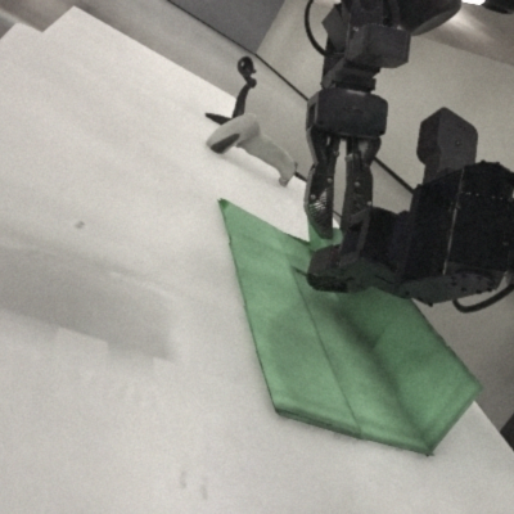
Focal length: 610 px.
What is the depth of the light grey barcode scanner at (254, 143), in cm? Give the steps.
True size ≈ 15.6 cm
Opposite edges: (219, 125), (297, 165)
Size in the image = sqrt((297 - 219)^2 + (165 - 125)^2) = 88 px
Distance from the camera = focal length * true size / size in the image = 610 * 15.6 / 88 = 108.1 cm
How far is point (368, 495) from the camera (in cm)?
41.6
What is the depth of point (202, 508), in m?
0.319
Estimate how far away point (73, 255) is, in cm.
47.3
